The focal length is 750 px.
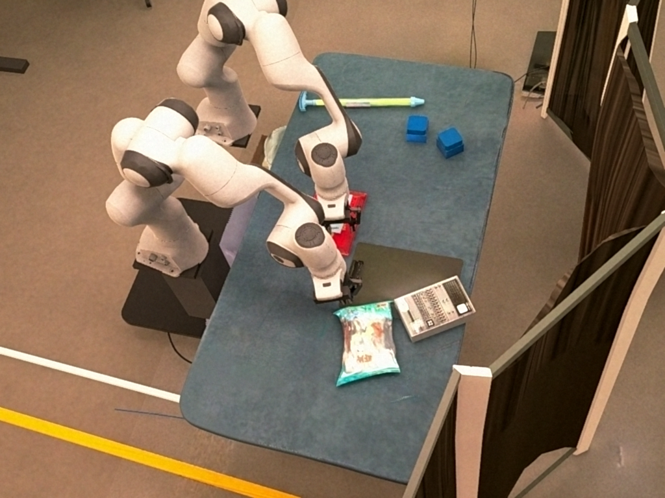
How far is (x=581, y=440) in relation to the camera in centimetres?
240.2

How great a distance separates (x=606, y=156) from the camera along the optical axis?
1.764m

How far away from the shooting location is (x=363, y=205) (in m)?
2.273

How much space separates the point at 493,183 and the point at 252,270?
773mm

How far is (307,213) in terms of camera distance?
71.93 inches

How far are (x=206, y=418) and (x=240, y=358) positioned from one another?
18.6 cm

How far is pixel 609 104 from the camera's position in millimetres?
1653

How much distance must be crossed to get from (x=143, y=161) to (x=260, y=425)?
778mm

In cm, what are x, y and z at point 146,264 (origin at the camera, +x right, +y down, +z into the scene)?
(-56.1, 4.6, 224.7)

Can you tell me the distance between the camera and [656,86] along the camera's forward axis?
1.468m

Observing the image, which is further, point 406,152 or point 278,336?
point 406,152

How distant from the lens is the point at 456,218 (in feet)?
7.270

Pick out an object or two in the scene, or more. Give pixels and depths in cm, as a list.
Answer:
- folding screen (510, 416): 153.6 cm
- grey box (417, 317): 201.7 cm
- long yellow-green toy (414, 100): 243.0 cm

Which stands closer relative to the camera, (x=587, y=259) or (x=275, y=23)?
(x=587, y=259)

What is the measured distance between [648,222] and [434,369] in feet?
2.362

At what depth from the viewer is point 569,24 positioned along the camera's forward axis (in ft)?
9.097

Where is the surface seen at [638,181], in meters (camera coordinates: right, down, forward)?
(0.608, -0.135, 1.482)

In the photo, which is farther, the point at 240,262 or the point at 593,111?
the point at 593,111
